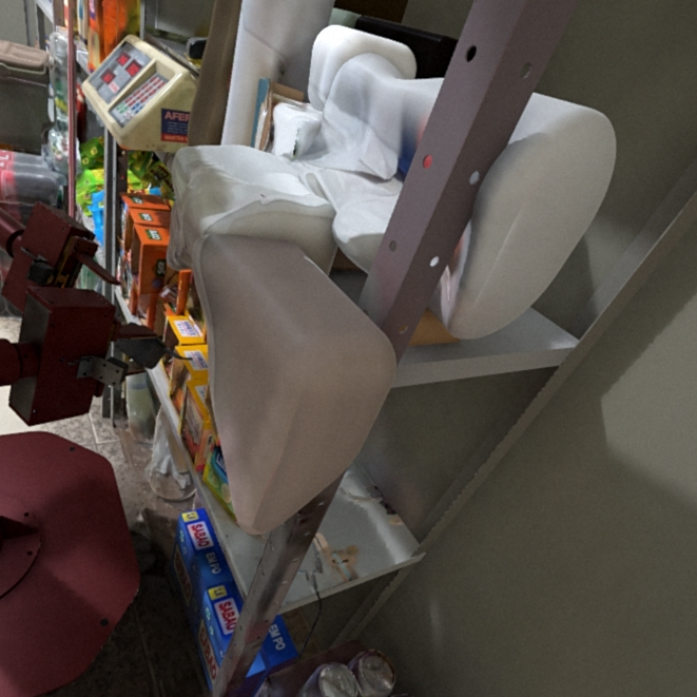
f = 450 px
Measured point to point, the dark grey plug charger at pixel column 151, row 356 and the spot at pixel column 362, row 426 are 0.367 m apart.
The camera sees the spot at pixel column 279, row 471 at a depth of 0.269 m.
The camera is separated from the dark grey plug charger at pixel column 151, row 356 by 0.543 m.
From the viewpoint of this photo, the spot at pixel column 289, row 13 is 0.465 m away.
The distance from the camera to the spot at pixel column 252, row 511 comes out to 0.281 m.
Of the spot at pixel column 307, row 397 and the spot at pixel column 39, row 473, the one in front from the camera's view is the spot at pixel column 307, row 397.
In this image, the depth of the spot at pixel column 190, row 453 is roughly 0.709 m.
